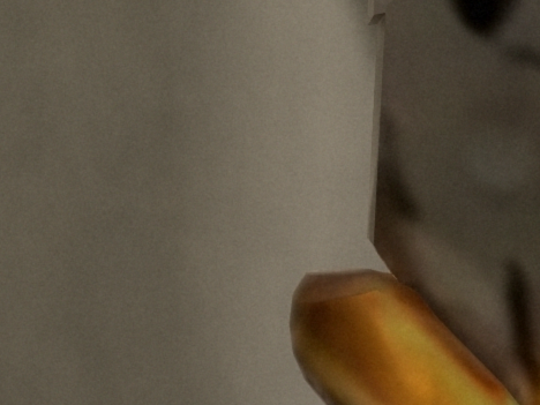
Are the camera and pixel x=287, y=103 separated by more than 8 centimetres? -> Yep.
What's the distance from my viewpoint to pixel x=368, y=98? Roughly is fine. Write numbers in words. -> Seventeen centimetres.
I need to know if pixel x=61, y=141 is closer than 30 centimetres to the camera. -> Yep.
From this vantage point, how far off is pixel x=94, y=383? Roughly is fine. Write numbers in words. -> Seventeen centimetres.
How far does pixel x=85, y=139 lie from the point of view of this shot? Roughly is fine. Write numbers in words. -> Seventeen centimetres.
What's the distance to pixel x=285, y=284 from the camera position? Roughly is fine. Write numbers in words. -> Seventeen centimetres.
What's the camera depth reading for pixel x=522, y=268? Roughly is fine. Write numbers in words. -> Nine centimetres.
